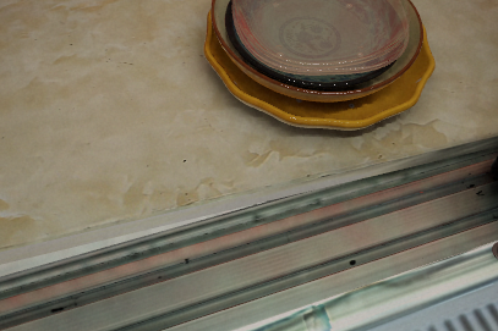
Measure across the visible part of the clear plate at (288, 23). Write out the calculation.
True size ≈ 14.1 cm
Opposite edges: (234, 9), (408, 9)
Size in the image = 408 − 234 = 174 px
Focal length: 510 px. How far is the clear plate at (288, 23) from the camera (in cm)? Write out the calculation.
Distance = focal length × true size ÷ size in the image = 510 × 14.1 ÷ 174 = 41.3 cm
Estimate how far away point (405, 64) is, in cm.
39.5
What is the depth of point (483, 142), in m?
0.413
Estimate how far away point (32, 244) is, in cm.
32.8
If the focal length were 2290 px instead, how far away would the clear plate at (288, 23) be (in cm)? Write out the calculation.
Distance = focal length × true size ÷ size in the image = 2290 × 14.1 ÷ 174 = 185.6 cm
